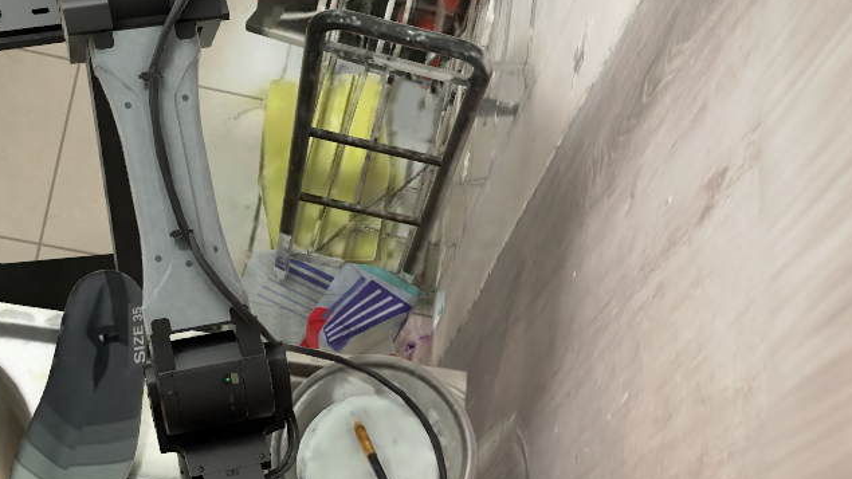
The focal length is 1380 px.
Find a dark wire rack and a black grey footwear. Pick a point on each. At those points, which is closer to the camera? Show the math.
Dark wire rack: at (387, 30), depth ≈ 129.5 cm
Black grey footwear: at (91, 448), depth ≈ 110.5 cm
Depths: 110.5 < 129.5
Closer: black grey footwear
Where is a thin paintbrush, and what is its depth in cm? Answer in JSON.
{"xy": [361, 438], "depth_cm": 113.3}
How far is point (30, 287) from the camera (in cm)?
192.0
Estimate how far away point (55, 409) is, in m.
1.104
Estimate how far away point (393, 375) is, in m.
1.135
